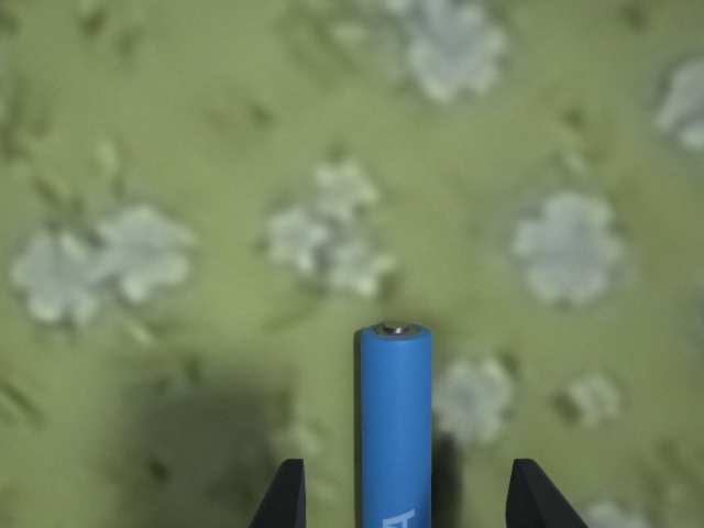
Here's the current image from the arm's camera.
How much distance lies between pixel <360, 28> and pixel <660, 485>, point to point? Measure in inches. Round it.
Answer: 4 in.
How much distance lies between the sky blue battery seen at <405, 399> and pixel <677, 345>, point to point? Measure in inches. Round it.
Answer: 2 in.
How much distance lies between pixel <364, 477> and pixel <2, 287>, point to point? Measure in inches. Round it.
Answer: 3 in.
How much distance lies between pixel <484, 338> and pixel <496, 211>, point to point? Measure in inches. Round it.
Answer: 1 in.
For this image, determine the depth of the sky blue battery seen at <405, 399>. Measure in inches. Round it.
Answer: 6 in.
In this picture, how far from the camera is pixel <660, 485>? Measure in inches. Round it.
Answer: 6 in.
